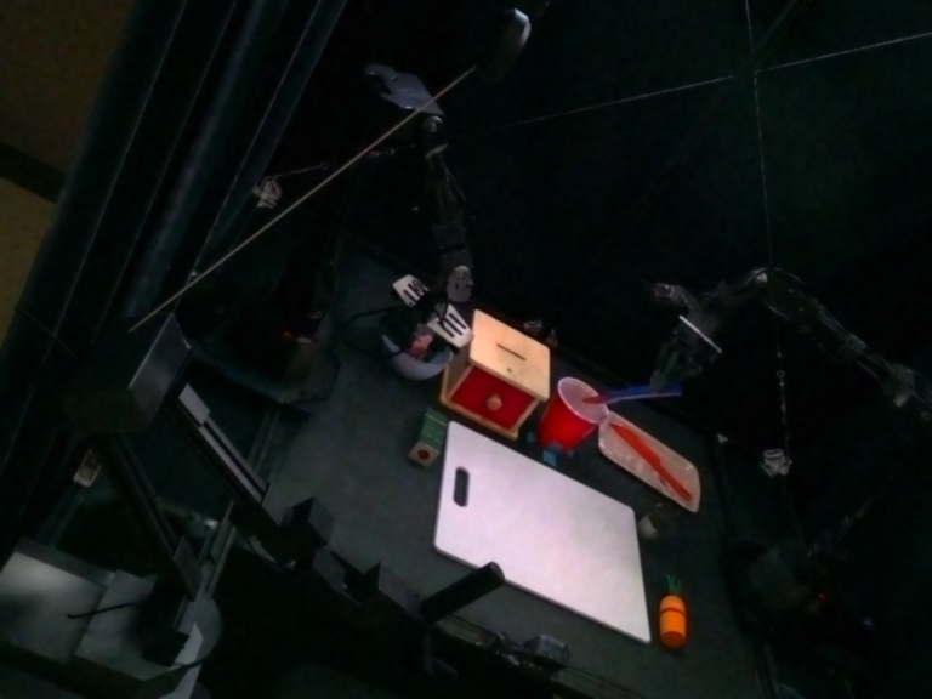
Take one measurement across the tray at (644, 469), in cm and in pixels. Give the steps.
Actual size ≈ 22.9 cm
Edge pixels: (599, 427), (700, 494)
Size in pixels = √((700 − 599)² + (494 − 427)²) = 121 px
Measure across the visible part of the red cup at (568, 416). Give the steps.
Actual size ≈ 13.2 cm
Edge pixels: (541, 445), (593, 390)
Size in pixels = √((593 − 541)² + (445 − 390)²) = 76 px
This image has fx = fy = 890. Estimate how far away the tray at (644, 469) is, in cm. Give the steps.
Distance from the camera = focal length × actual size ÷ size in pixels = 890 × 22.9 ÷ 121 = 168.4 cm
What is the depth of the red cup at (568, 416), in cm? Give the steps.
Distance from the camera = focal length × actual size ÷ size in pixels = 890 × 13.2 ÷ 76 = 154.6 cm
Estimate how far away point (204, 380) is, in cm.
122.5
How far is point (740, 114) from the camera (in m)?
1.51
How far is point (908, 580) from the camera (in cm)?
153.9
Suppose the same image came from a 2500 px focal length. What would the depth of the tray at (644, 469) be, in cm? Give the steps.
Distance from the camera = focal length × actual size ÷ size in pixels = 2500 × 22.9 ÷ 121 = 473.1 cm
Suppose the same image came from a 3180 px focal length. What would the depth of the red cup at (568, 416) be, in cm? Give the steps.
Distance from the camera = focal length × actual size ÷ size in pixels = 3180 × 13.2 ÷ 76 = 552.3 cm
